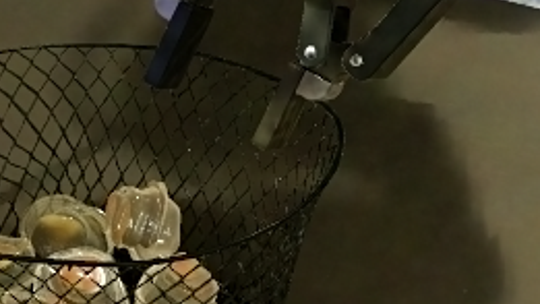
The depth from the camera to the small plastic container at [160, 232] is 635mm.
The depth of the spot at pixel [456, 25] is 962mm.
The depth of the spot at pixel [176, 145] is 791mm.
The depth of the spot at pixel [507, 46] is 934mm.
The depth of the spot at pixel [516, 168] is 783mm.
